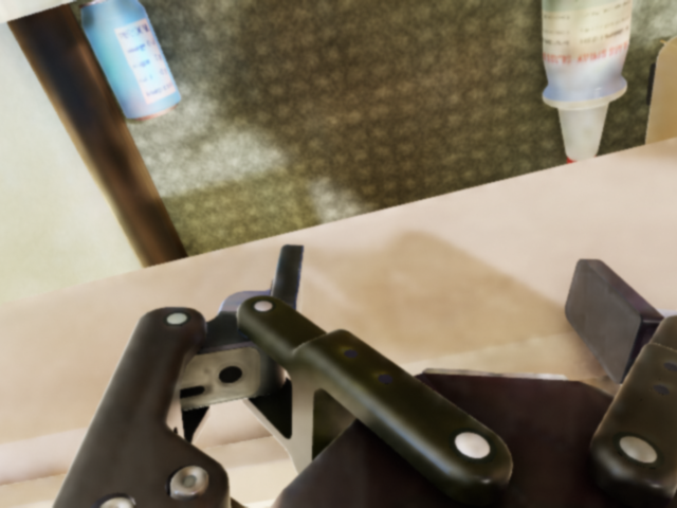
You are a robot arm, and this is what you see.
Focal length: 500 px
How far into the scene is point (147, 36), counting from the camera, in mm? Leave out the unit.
520

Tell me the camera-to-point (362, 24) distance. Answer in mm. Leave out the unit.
554

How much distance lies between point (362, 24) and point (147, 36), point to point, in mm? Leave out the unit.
231

